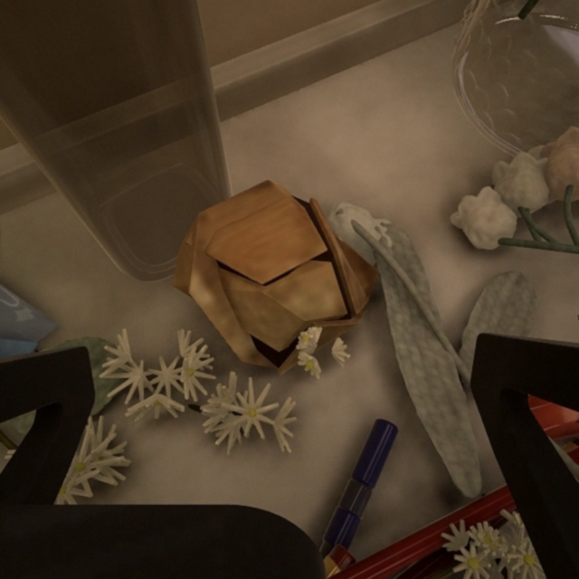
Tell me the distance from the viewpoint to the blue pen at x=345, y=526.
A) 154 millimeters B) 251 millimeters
A)
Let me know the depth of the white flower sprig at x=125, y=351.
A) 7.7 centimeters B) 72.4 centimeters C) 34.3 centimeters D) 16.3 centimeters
D)
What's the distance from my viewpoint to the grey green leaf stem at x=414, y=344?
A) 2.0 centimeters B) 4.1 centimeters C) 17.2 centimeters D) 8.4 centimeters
C)
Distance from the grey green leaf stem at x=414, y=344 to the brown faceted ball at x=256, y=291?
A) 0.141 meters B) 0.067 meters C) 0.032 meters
B)
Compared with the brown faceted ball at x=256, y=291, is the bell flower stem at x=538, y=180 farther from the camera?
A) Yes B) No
A)
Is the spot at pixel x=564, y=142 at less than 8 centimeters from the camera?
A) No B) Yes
A)
